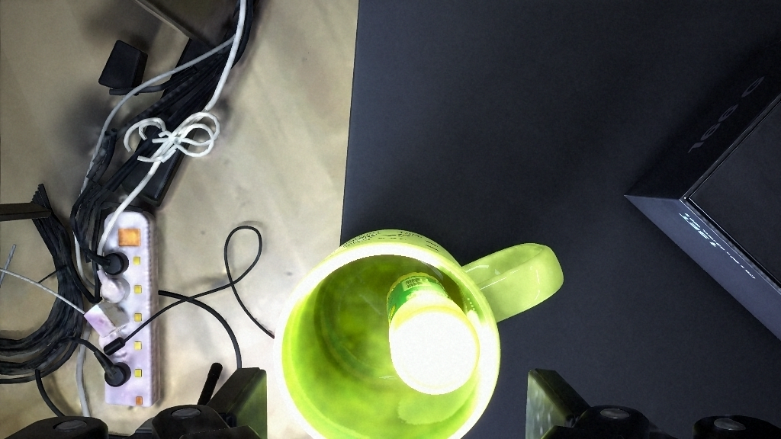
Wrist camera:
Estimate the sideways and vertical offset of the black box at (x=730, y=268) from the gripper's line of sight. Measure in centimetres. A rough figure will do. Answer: Jog 15 cm to the right and 2 cm up.
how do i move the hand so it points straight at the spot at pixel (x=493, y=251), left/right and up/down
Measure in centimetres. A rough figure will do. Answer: Correction is 5 cm to the right and 2 cm up.
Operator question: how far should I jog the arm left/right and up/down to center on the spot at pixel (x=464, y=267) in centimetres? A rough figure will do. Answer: Shift 3 cm to the right and 1 cm up.
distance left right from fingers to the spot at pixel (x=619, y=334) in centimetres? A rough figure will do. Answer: 11 cm to the right or so.
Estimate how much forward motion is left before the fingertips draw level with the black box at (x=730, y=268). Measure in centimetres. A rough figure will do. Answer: The black box at (x=730, y=268) is 14 cm ahead.
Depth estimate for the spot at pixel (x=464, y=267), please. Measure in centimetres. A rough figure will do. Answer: I'd say 35 cm.
